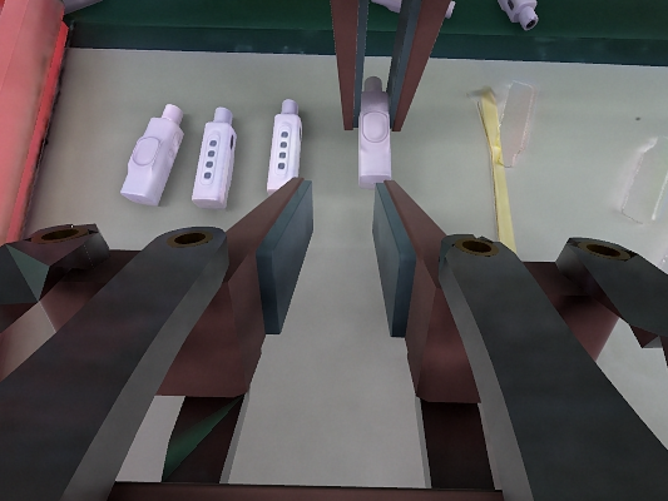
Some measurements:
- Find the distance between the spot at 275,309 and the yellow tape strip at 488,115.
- about 7.0 in
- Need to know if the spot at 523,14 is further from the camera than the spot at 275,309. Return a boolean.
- true
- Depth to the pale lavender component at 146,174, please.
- about 5.9 in
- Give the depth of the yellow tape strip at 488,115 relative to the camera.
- about 6.6 in
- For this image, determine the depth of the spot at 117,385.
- about 0.8 in
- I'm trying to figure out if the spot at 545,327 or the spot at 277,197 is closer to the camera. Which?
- the spot at 545,327
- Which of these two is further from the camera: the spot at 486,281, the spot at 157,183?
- the spot at 157,183
